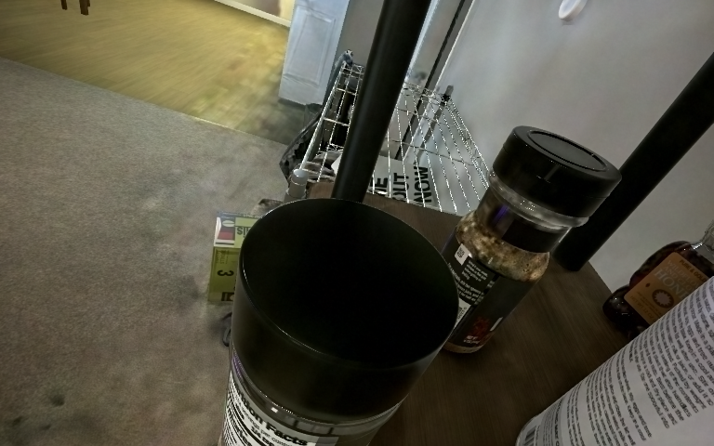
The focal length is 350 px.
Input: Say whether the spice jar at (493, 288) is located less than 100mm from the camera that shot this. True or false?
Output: False.
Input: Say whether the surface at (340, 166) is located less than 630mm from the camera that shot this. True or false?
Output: True.
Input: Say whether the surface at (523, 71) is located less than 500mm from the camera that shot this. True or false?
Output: False.
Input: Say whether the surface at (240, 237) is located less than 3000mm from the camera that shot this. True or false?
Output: True.
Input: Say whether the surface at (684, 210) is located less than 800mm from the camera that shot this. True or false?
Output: True.
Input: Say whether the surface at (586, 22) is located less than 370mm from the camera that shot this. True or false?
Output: False.
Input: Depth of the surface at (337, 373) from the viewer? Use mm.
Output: 66mm.
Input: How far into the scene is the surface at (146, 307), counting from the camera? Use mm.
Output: 1312mm.
